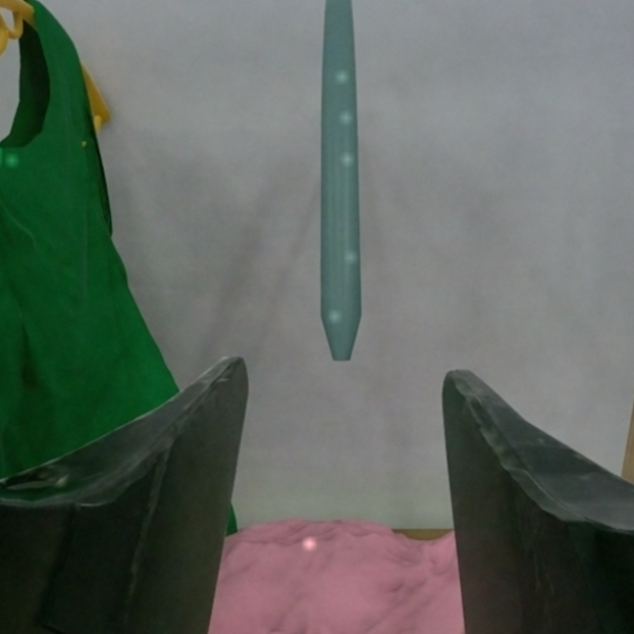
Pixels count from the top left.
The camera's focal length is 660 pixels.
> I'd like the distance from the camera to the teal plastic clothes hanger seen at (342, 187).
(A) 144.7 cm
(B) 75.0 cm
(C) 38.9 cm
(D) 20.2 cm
D
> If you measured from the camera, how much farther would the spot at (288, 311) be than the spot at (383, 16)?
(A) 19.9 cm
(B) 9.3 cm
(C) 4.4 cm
B
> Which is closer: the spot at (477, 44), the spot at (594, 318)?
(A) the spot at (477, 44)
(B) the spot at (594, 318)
A
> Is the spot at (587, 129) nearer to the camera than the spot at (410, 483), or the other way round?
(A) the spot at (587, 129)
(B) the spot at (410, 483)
A
